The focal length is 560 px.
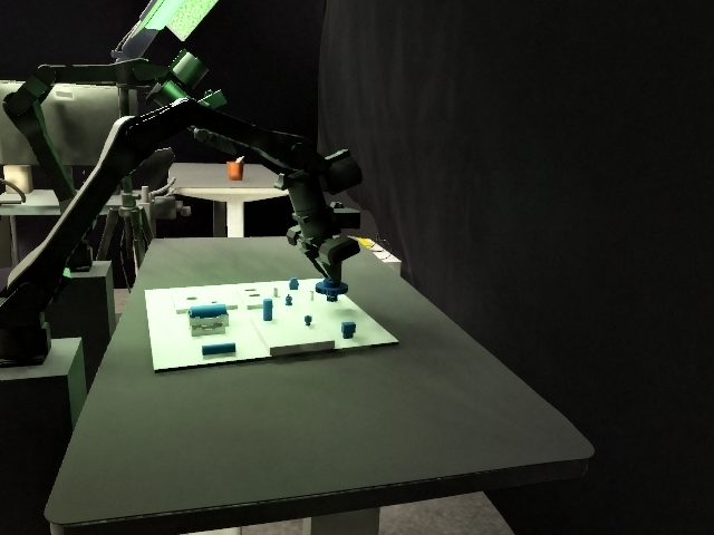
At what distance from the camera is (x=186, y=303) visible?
1.044 metres

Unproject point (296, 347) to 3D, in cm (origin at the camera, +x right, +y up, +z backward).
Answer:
(-9.4, -12.3, -87.2)

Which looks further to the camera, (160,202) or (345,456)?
(160,202)

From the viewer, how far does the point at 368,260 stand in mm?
1477

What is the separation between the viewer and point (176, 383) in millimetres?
771

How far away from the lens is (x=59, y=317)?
1239 millimetres

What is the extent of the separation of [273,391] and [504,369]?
0.354 metres

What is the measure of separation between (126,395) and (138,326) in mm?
252

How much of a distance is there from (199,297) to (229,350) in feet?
0.866

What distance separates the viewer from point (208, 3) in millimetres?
1239

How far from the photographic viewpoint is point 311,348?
0.882m

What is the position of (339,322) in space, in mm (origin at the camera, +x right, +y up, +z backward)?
(-31, -99, -1010)

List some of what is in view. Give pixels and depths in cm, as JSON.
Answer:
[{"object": "large blue gear", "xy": [329, 287], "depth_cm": 104.2}, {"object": "thick blue cylinder", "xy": [203, 312], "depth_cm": 95.3}]

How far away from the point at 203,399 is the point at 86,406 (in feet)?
0.462

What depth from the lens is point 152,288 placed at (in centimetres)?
117.4

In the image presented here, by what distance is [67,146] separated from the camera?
227.8 cm

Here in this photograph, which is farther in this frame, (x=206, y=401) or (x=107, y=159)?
(x=107, y=159)

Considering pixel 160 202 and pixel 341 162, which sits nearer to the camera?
pixel 341 162
